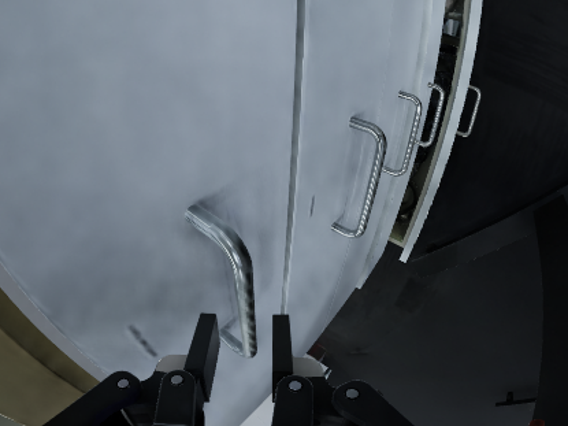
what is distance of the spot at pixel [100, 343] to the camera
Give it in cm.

9.3 cm

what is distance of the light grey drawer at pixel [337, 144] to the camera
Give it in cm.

19.4 cm

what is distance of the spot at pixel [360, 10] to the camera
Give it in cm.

14.5 cm

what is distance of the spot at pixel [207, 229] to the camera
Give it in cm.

10.1 cm

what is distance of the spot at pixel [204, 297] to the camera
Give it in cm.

14.2 cm

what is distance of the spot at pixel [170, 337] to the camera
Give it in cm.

13.1 cm

